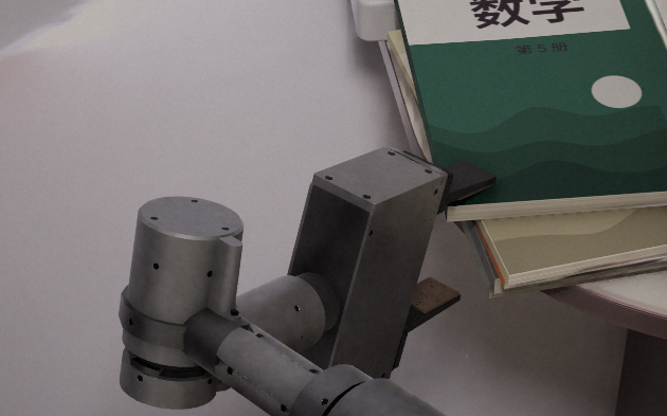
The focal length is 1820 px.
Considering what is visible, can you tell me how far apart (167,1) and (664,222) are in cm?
46.5

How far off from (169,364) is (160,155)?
0.64 meters

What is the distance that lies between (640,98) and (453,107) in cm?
12.8

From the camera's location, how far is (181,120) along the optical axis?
4.960 feet

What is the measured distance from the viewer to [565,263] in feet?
3.73

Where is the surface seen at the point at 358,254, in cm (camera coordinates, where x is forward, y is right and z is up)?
(102.6, 1.4, -2.6)

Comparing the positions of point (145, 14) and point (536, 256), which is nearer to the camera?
point (536, 256)

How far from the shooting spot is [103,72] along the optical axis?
1.46 m

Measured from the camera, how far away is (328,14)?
1.46 metres

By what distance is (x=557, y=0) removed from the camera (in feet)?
4.32

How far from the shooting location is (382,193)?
1.03 m

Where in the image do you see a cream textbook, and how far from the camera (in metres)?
(520, 246), 1.148 metres

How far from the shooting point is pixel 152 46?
1.46 m

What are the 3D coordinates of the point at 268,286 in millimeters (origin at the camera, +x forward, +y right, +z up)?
(1011, -36, -44)

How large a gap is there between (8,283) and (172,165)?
0.19m

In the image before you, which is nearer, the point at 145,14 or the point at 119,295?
the point at 145,14

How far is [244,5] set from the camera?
1443 millimetres

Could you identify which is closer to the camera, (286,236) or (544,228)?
(544,228)
